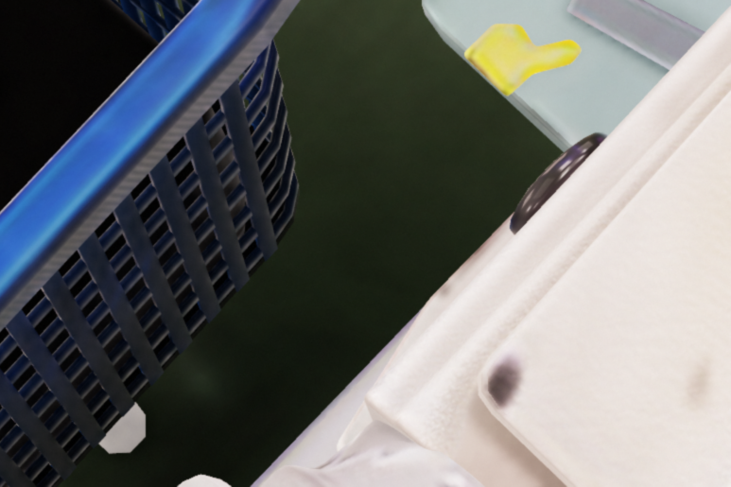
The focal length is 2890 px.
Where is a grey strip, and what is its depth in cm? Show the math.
Pixel: (613, 5)
Edge pixels: (623, 44), (645, 1)
Apparent span = sqrt((645 - 623)**2 + (44 - 1)**2) = 48 px
Real span ~ 1.9 cm
Depth = focal length * real span / apparent span = 2890 * 1.9 / 48 = 114.4 cm
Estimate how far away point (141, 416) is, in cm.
182.0
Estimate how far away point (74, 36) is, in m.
1.32
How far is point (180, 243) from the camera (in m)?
1.29
